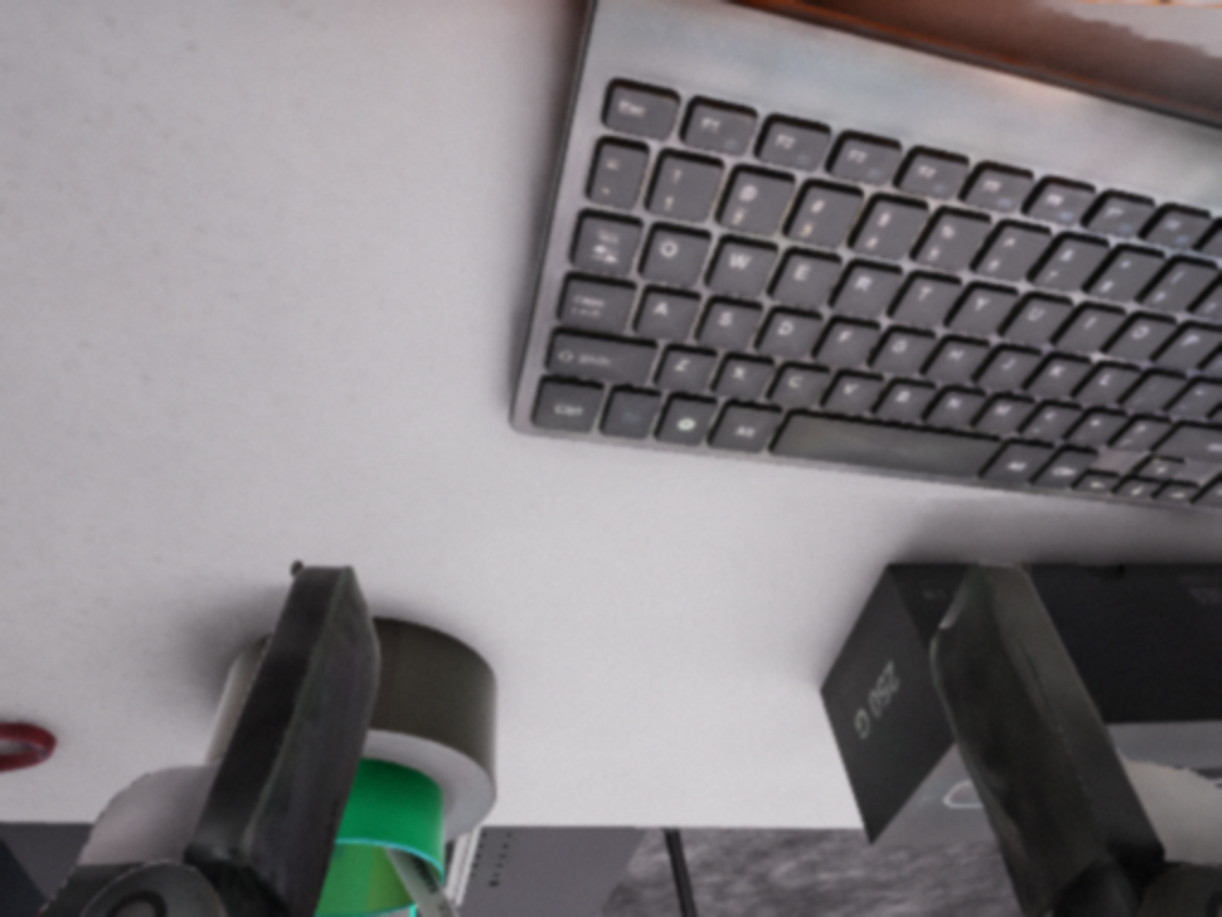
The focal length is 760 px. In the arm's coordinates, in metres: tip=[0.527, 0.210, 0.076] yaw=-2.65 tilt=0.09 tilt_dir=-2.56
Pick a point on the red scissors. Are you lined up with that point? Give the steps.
Red scissors: pixel (10, 762)
Spot straight below the gripper: (600, 248)
Offset right in the picture ≈ -0.273 m
Offset up in the picture ≈ -0.249 m
Picture right, in the arm's axes = (cos(yaw), sin(yaw)) = (cos(-2.65), sin(-2.65)) = (-0.882, -0.472)
Picture up, in the arm's axes = (-sin(yaw), cos(yaw)) = (0.472, -0.882)
Move = offset right · picture right + offset up · picture up = -0.273 · (-0.882, -0.472) + (-0.249) · (0.472, -0.882) = (0.123, 0.348) m
Target = tip + move = (0.527, 0.210) + (0.123, 0.348) = (0.650, 0.558) m
Length of the move = √(0.123² + 0.348²) = 0.369 m
Lined up (within 0.02 m)? 0.369 ≥ 0.02, so no
